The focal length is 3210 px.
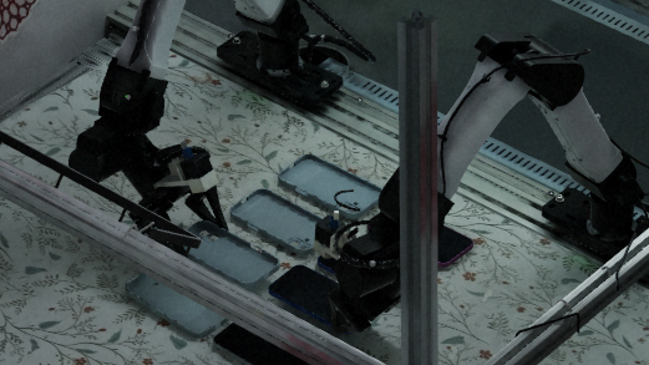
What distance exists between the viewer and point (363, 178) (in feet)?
15.031

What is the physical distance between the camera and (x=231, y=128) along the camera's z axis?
4701 mm

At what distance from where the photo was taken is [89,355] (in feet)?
14.143

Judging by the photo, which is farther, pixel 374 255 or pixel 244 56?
pixel 244 56

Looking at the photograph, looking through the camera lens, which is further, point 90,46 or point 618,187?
point 90,46

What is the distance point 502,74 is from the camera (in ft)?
13.456

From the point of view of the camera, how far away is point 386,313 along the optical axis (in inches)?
171.94

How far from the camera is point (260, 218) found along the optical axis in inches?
178.36

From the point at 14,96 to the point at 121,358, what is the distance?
669 mm

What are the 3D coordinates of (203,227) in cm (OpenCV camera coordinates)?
(-16.9, 6.3, 448.6)

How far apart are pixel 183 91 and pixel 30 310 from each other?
0.534m

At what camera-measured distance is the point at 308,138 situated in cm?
467.9

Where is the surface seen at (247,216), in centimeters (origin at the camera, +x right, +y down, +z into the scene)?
(-10.9, 4.8, 453.6)

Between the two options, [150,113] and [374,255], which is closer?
[374,255]

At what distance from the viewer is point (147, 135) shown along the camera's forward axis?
4.692 meters

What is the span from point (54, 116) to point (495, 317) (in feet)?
2.575

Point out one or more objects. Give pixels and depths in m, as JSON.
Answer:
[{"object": "black phone", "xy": [305, 292], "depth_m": 4.354}]

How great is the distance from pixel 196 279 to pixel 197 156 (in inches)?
24.77
